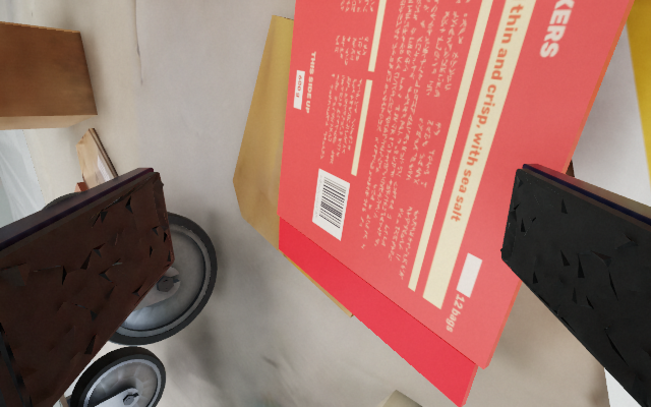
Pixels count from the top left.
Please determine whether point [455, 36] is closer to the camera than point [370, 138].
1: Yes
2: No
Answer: 1
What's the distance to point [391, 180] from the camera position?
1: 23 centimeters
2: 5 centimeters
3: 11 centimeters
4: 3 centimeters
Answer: 1
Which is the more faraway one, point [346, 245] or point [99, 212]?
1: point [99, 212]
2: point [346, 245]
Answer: 2
